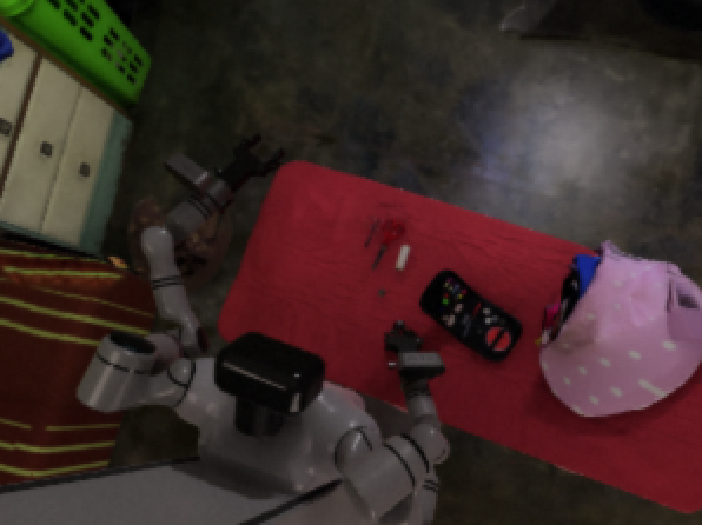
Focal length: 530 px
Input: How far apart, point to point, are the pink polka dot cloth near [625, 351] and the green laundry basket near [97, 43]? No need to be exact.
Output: Just about 7 feet.
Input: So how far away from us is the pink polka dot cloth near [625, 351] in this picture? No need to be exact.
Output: Approximately 3 feet.
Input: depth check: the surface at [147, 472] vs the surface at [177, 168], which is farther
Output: The surface at [177, 168] lies farther out.
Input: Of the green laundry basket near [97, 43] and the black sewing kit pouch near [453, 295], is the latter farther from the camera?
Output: No
